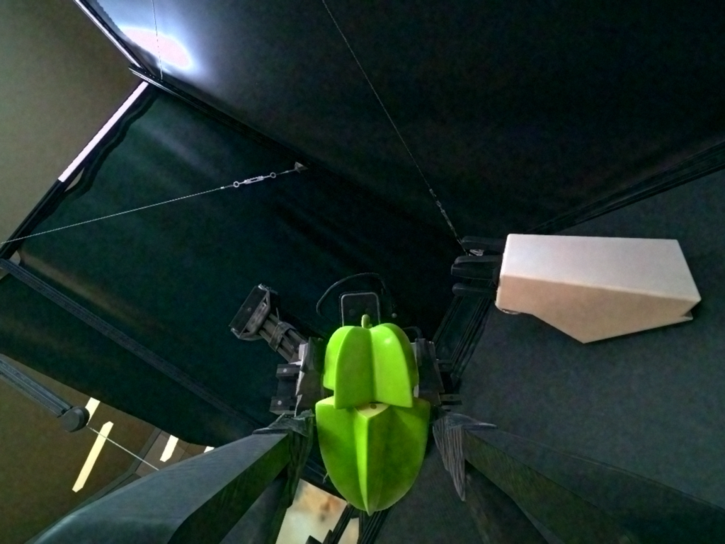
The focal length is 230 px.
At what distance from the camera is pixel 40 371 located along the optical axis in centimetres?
70.7

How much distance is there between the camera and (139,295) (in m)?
0.71

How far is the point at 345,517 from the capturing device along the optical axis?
0.62 metres

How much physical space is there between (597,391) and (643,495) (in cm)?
28.5

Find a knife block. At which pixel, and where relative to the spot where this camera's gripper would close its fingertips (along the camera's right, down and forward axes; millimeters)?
[623,292], offset (222, -49, 97)

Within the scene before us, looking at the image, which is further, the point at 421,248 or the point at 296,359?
the point at 421,248

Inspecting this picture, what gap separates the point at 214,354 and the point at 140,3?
0.86m

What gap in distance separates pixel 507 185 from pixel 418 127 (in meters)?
0.20

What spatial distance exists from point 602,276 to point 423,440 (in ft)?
0.78

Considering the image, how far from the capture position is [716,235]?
21.4 centimetres

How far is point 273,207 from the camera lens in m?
0.75

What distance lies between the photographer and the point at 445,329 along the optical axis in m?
0.68

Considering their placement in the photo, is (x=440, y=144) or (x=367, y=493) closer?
(x=367, y=493)

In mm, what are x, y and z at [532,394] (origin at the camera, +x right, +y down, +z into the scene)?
(220, 159, 303)

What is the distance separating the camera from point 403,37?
305 mm

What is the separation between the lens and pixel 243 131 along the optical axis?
2.425ft

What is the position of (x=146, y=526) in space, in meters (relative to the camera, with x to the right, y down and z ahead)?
(-0.033, 0.039, 0.036)
